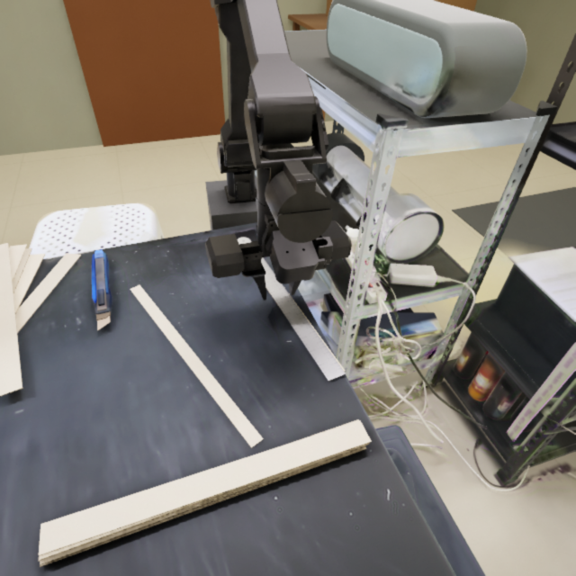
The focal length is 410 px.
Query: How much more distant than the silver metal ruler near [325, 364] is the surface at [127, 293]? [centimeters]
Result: 9.2 centimeters
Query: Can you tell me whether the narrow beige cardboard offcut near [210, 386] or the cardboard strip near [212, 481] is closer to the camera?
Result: the cardboard strip
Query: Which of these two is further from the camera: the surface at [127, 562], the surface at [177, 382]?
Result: the surface at [177, 382]
